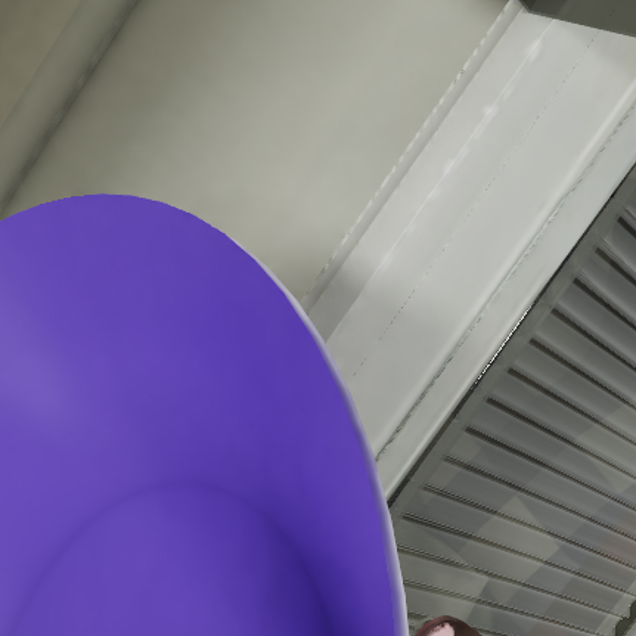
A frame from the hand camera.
Out of the surface at (58, 307) and the surface at (164, 21), closest to the camera is the surface at (58, 307).
Out of the surface at (177, 630) and the surface at (371, 365), closest to the camera is the surface at (177, 630).
Out of the surface at (58, 332) and the surface at (428, 139), closest to the camera is the surface at (58, 332).
Along the camera's viewing axis, the surface at (261, 511) is 20 cm out.
